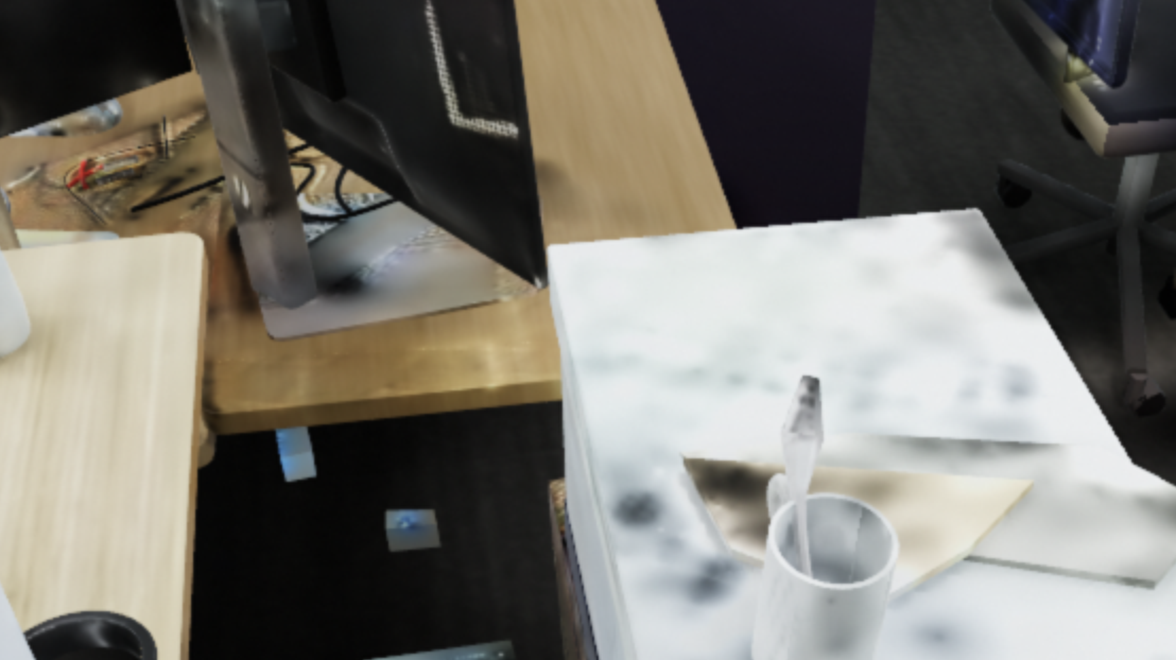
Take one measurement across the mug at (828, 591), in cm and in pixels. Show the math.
Actual size ≈ 6.7 cm
Endpoints: (760, 584), (889, 598)
Apparent size = √((889 - 760)² + (598 - 584)²) = 130 px
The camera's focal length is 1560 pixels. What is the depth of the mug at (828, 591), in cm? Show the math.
Distance = focal length × actual size / apparent size = 1560 × 6.7 / 130 = 80.4 cm
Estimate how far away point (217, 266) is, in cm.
150.9
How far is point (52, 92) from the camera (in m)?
1.44
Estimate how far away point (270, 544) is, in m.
2.30
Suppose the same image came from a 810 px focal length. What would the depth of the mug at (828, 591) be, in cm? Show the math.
Distance = focal length × actual size / apparent size = 810 × 6.7 / 130 = 41.7 cm
